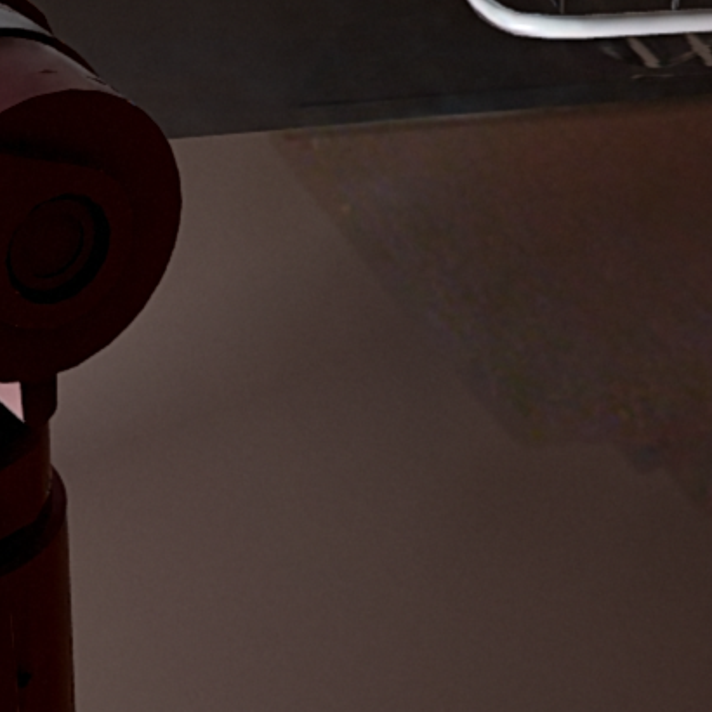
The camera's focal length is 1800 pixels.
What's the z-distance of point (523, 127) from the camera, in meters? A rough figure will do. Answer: Approximately 1.28 meters
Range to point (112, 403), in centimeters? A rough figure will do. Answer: Approximately 132 centimeters
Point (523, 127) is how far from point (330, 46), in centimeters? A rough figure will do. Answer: Approximately 27 centimeters
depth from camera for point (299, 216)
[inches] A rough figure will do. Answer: Approximately 51 inches
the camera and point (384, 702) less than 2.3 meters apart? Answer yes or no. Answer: Yes
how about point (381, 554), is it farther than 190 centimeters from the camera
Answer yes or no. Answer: No
